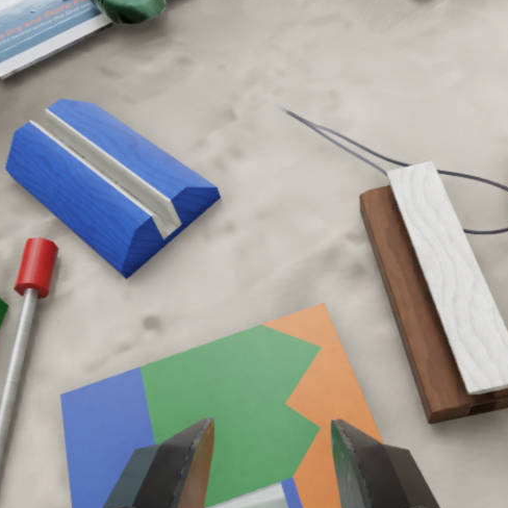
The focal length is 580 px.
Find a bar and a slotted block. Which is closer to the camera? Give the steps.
Bar: pixel (418, 252), depth ≈ 23.2 cm
Slotted block: pixel (115, 166), depth ≈ 29.1 cm
Depths: 23.2 < 29.1
Closer: bar
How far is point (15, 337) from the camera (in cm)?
25.9
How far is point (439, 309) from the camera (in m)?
0.217
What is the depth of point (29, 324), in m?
0.264
